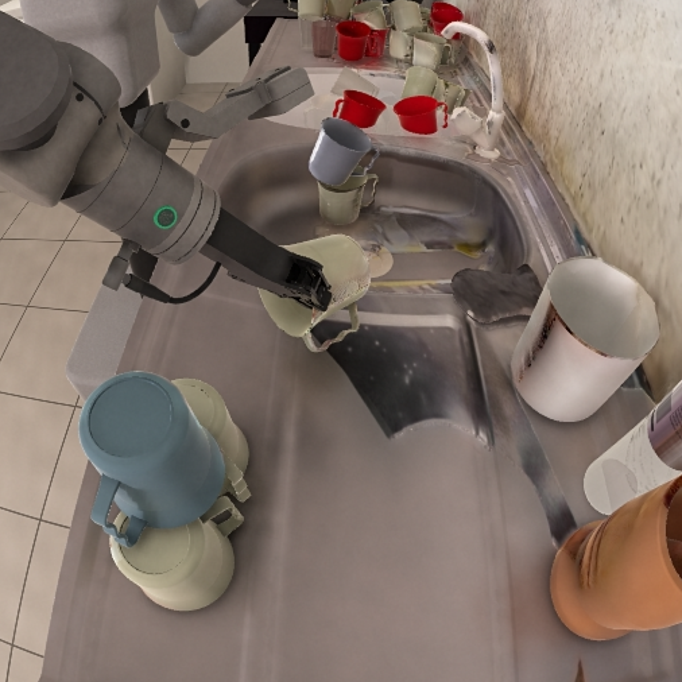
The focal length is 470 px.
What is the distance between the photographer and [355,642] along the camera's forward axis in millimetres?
321

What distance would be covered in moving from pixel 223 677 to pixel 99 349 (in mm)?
1086

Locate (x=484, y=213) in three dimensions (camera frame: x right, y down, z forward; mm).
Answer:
(251, -216, 760)

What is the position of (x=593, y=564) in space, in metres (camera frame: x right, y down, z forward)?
(0.191, 0.174, 0.293)

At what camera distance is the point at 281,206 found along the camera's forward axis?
794 millimetres

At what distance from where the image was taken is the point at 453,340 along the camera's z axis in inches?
20.10

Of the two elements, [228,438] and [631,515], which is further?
[228,438]

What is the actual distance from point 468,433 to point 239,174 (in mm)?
526

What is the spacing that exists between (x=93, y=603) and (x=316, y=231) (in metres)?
0.634

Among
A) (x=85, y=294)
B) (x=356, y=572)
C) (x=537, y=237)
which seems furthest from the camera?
(x=85, y=294)

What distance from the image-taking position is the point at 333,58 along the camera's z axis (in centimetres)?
103.7

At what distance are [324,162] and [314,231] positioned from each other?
0.419ft

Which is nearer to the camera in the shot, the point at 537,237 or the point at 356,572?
the point at 356,572

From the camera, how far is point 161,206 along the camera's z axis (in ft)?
0.782

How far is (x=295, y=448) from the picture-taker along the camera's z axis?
1.387 ft

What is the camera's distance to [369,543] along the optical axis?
0.373 metres

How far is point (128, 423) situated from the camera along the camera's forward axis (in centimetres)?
24.2
